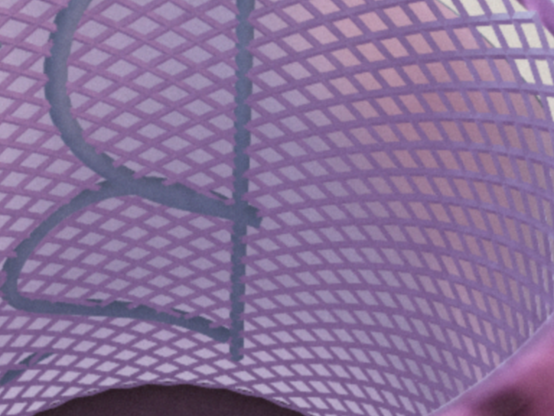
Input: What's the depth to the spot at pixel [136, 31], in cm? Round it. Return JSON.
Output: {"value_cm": 14}
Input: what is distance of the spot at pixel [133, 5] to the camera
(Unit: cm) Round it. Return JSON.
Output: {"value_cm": 14}
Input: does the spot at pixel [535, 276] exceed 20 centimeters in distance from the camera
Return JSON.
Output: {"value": false}
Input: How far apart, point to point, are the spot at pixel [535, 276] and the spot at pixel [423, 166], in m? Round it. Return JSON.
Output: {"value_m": 0.02}
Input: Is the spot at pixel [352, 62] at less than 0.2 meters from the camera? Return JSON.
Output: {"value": true}
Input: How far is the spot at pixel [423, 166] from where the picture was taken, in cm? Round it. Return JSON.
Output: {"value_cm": 13}
